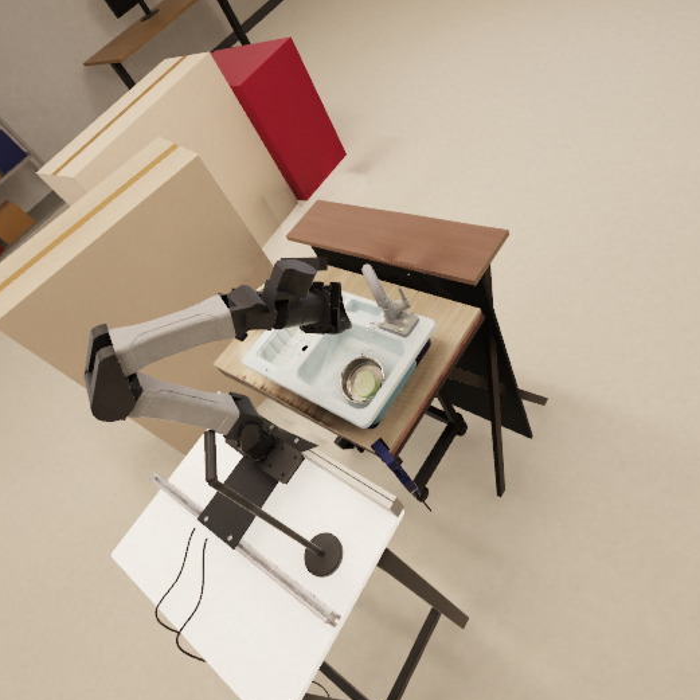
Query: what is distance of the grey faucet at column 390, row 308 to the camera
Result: 1.043 m
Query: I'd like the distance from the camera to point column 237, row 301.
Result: 0.843 m
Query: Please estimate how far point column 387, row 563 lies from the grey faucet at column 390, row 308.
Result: 0.493 m
